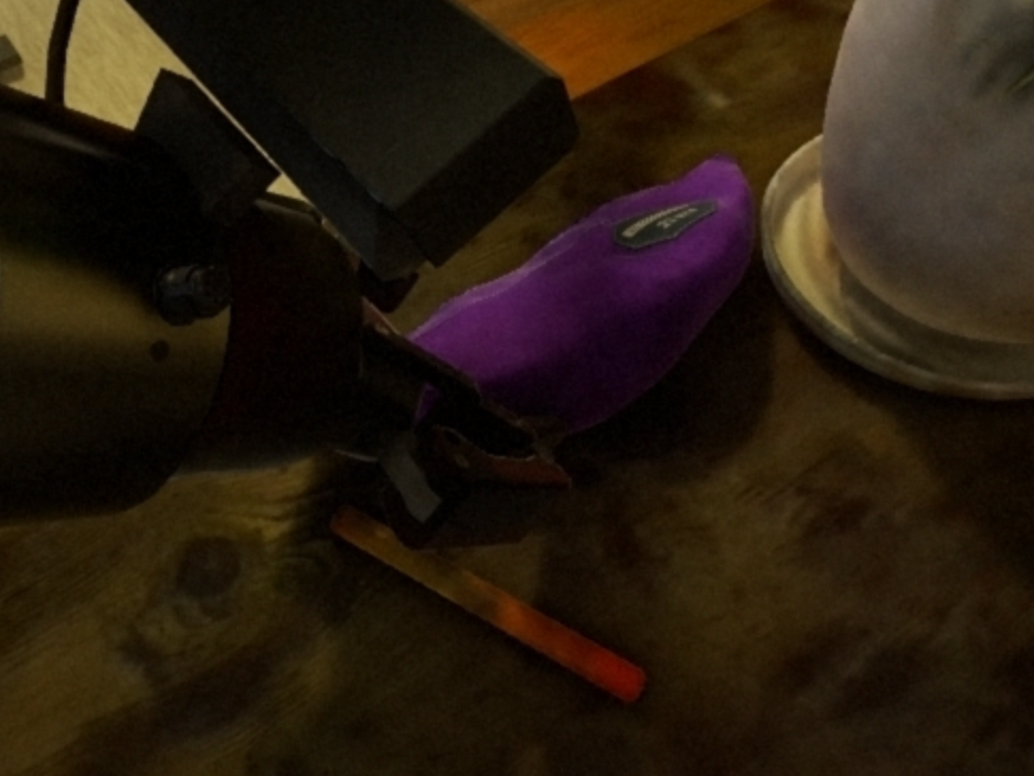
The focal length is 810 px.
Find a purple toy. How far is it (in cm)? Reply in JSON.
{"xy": [627, 310], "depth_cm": 30.3}
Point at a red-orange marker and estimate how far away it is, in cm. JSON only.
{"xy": [457, 587], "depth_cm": 29.7}
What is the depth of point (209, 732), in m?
0.287
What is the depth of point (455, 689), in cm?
28.9
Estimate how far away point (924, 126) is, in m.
0.258
